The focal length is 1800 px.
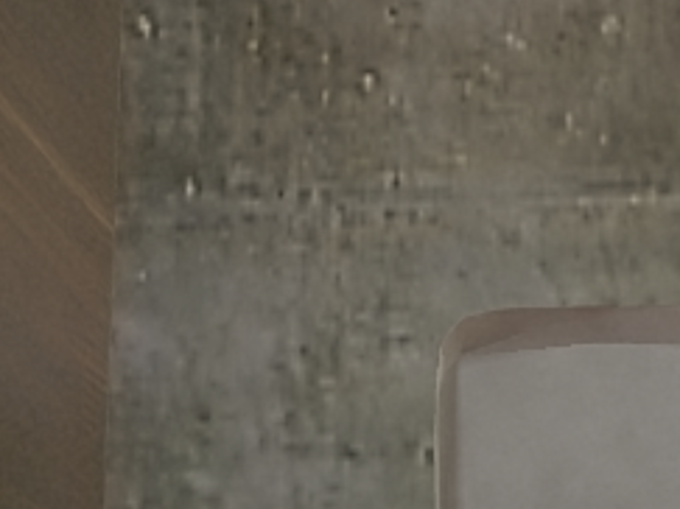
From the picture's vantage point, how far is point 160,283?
2.962ft

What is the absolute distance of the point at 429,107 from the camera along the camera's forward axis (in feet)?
2.990

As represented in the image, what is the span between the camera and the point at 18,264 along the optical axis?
75.9 cm

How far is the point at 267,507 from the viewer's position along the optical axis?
2.830ft

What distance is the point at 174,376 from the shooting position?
888mm

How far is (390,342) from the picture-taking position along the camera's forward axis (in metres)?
0.878

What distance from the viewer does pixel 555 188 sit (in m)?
0.890
